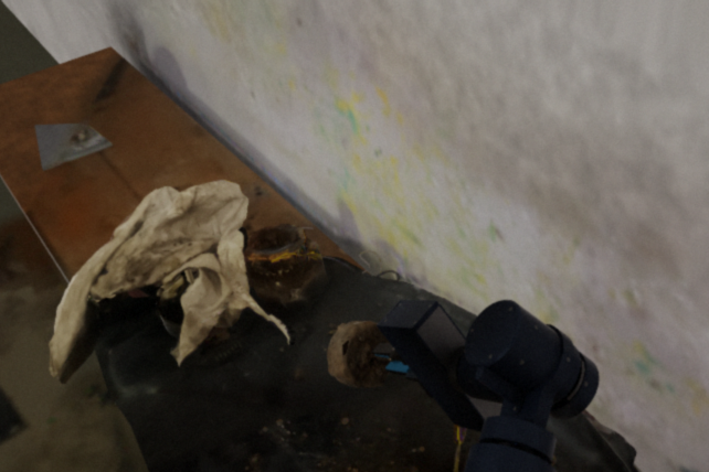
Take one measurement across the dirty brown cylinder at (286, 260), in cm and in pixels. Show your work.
Real size: about 13.3 cm
Edge pixels: (260, 229), (317, 297)
Apparent size = sqrt((317 - 260)^2 + (297 - 229)^2) = 89 px
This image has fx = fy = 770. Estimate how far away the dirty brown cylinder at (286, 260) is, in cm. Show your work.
Distance from the camera = focal length * real size / apparent size = 770 * 13.3 / 89 = 115.1 cm
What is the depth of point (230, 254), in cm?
111.6
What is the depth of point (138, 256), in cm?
105.6
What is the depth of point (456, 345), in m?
0.814
